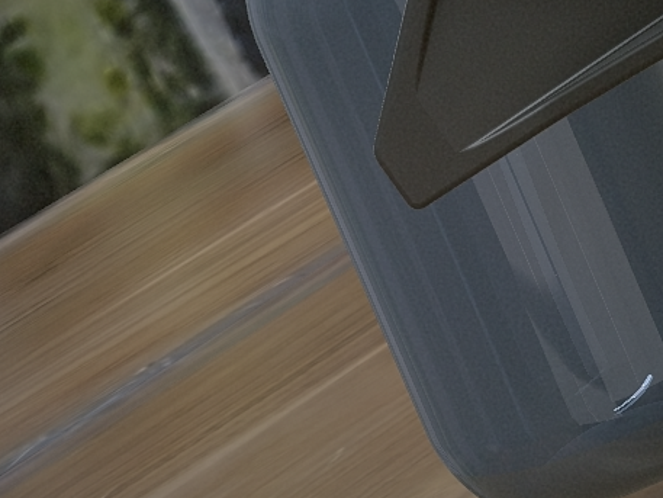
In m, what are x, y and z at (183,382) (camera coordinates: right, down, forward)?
(-0.035, 0.031, 0.832)

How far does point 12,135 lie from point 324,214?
24.8cm

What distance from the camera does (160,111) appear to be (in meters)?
1.209

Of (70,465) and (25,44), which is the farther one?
(25,44)

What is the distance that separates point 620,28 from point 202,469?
224mm

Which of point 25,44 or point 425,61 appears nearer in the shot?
point 425,61

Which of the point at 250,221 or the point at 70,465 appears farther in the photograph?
the point at 250,221

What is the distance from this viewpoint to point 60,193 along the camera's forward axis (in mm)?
1179

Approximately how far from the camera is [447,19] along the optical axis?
1.825 ft

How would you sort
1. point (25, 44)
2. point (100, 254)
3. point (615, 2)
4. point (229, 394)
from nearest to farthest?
point (615, 2)
point (229, 394)
point (100, 254)
point (25, 44)

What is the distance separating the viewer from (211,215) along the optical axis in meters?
1.010

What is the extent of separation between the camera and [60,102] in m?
1.187

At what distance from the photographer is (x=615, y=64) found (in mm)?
549

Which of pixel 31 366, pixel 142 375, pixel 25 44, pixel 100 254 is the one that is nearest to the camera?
pixel 142 375

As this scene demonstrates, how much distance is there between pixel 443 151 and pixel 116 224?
50.7 centimetres

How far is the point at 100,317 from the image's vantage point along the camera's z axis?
944 mm

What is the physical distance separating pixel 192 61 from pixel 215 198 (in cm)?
19.1

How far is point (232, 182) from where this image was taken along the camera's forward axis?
3.426 feet

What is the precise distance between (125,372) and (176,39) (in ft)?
1.182

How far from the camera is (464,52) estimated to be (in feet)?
1.828

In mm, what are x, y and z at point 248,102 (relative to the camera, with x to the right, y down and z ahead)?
(-27, -48, 1166)

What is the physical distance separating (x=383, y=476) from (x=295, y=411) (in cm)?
7.9

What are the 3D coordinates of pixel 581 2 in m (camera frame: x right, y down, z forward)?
(0.039, -0.038, 0.554)
